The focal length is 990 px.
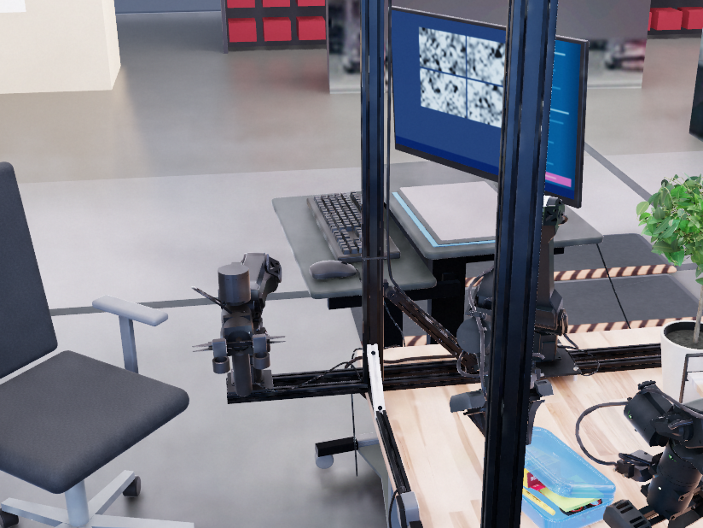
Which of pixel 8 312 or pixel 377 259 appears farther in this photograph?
pixel 8 312

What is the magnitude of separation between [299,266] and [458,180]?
615mm

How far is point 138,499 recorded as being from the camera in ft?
9.974

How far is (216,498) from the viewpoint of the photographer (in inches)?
119.58

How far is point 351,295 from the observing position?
230.0 cm

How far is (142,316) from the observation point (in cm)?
270.6

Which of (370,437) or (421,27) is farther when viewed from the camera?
(370,437)

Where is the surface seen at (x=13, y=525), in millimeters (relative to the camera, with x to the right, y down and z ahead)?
(-991, 767, 2922)

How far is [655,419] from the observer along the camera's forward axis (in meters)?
1.281

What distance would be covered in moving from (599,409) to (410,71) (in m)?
1.007

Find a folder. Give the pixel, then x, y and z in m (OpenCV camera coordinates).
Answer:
(415, 218), at (0.164, -0.116, 2.514)

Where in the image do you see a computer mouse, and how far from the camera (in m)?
(344, 269), 2.350 m

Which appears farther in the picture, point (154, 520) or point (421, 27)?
point (154, 520)

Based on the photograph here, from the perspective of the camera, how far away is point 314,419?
11.299 feet

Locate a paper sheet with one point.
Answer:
[456,209]

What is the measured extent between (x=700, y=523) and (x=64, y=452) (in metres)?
1.482

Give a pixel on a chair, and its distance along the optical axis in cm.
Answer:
[43, 450], 238.9 cm

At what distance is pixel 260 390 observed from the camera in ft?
6.432

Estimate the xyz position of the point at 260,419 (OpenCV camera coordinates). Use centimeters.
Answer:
(-31.6, 54.0, 344.9)

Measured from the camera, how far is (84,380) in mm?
2695

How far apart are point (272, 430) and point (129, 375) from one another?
31.18 inches
